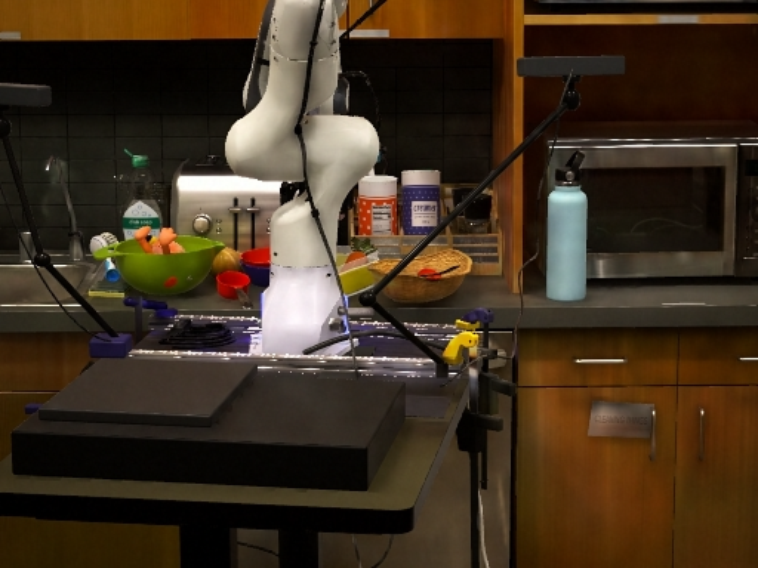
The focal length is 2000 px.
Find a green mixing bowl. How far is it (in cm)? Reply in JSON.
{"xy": [194, 264], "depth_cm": 373.8}
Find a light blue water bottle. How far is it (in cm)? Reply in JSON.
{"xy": [558, 259], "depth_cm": 369.0}
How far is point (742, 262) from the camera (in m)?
3.835
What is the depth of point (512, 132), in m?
3.723
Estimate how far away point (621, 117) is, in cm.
420.1
